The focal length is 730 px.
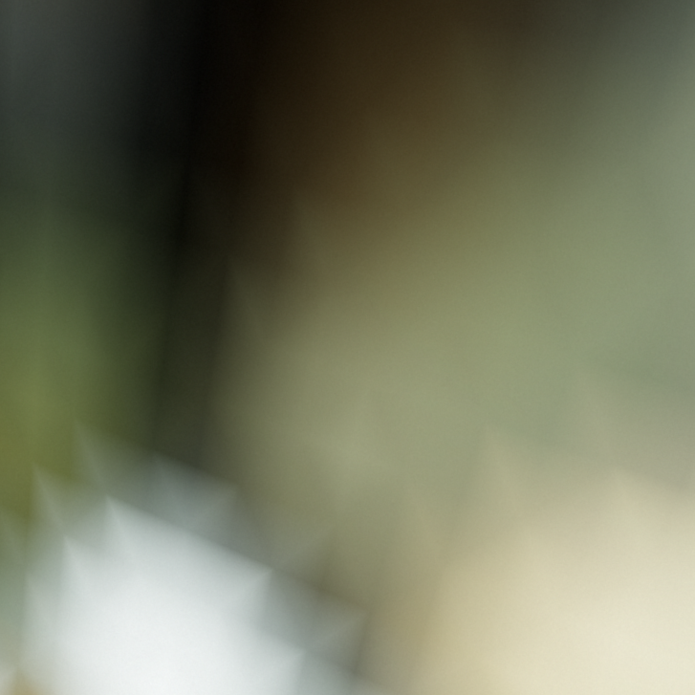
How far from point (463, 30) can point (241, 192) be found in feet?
0.275

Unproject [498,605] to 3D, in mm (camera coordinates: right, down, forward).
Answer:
(49, 83, 237)

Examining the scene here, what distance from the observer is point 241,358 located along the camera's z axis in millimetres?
252

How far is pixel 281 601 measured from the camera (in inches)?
10.64

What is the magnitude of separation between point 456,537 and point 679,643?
7.1 cm

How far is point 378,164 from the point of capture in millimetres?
218

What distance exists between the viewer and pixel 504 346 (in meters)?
0.216

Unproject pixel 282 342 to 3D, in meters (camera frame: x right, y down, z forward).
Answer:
(-0.022, -0.002, 0.244)

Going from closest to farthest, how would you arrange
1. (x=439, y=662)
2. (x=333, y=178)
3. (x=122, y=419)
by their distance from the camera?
1. (x=333, y=178)
2. (x=439, y=662)
3. (x=122, y=419)

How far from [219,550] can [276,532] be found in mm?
28

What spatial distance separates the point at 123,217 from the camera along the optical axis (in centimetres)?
25.6

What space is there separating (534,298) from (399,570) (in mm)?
104

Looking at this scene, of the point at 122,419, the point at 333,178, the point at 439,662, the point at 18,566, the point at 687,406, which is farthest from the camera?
the point at 18,566

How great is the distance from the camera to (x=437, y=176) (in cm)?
21.2

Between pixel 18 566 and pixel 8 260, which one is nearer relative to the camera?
pixel 8 260

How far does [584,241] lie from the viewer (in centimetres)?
20.1

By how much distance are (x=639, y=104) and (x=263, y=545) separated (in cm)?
18.8

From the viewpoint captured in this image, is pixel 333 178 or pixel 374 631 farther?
pixel 374 631

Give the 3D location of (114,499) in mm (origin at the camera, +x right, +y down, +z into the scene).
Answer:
(-93, 60, 290)

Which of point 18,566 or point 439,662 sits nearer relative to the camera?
point 439,662

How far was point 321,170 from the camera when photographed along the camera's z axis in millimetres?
225

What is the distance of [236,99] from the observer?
230 millimetres

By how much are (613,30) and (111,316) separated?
18.8 cm
